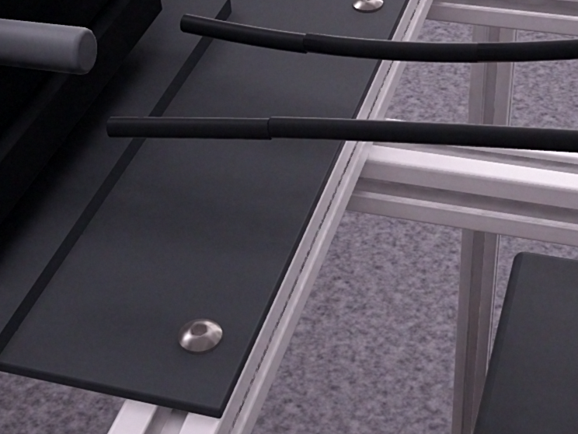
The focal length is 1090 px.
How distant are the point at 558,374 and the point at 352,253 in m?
0.588

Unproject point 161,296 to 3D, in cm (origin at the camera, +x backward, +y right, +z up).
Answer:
(-22.7, -2.6, -1.6)

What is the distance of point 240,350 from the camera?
21.4cm

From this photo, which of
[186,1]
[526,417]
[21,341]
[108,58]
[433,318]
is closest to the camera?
[21,341]

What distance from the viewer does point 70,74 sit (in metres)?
0.243

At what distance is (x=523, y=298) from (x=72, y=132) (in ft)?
1.164

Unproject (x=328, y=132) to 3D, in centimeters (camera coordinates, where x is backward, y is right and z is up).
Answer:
(-20.7, 0.7, 1.6)

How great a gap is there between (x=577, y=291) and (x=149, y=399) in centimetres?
40.2

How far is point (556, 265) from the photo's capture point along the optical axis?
584mm

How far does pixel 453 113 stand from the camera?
1281mm

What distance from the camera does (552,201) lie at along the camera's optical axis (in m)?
0.284

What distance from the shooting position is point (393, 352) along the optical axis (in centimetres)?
100.8

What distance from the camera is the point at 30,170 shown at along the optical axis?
23.3cm

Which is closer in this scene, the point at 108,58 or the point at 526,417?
the point at 108,58

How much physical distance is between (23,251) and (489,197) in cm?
12.9

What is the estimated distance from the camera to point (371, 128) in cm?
20.4

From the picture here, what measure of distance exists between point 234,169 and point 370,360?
2.507ft

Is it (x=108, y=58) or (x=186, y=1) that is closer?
(x=108, y=58)

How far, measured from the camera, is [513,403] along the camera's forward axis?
517 mm

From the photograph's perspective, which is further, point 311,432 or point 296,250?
point 311,432

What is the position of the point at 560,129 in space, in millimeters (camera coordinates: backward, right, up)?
(-196, 49, 16)

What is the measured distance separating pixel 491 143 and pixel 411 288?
0.877 m

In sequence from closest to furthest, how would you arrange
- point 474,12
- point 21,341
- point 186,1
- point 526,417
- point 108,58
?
point 21,341
point 108,58
point 186,1
point 474,12
point 526,417
